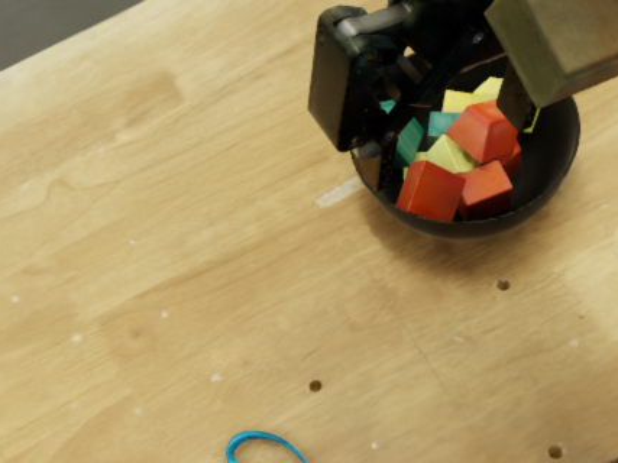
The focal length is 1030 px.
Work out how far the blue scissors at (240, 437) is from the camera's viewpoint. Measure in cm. 73.6 cm
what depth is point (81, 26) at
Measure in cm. 135.5 cm
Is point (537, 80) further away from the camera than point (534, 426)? no
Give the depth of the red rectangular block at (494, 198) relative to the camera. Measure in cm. 77.7 cm
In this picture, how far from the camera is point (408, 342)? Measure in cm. 76.4 cm
